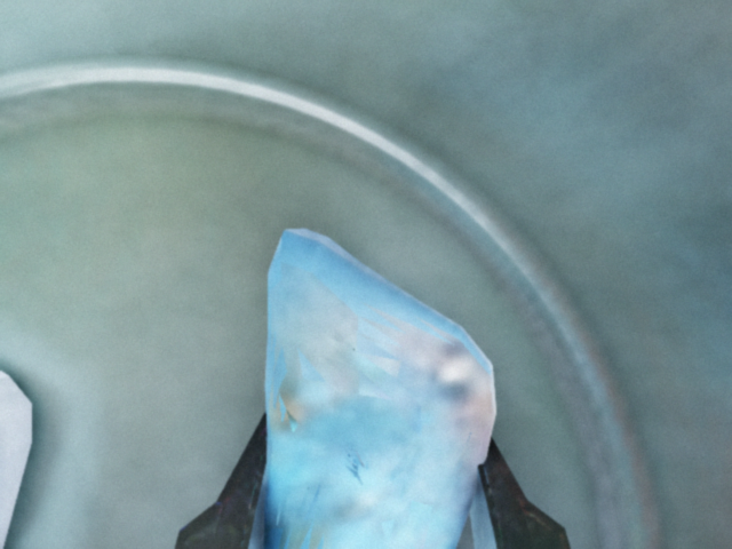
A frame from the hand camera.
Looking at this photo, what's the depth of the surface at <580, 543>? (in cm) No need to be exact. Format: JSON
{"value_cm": 15}
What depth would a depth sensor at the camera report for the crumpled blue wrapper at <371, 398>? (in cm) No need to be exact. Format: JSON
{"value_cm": 9}
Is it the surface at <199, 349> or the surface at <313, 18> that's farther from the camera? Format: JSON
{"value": "surface at <199, 349>"}
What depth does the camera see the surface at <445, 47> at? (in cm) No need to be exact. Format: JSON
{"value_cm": 12}
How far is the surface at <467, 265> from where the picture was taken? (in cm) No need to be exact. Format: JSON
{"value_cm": 16}
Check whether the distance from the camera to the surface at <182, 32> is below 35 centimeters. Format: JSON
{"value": true}
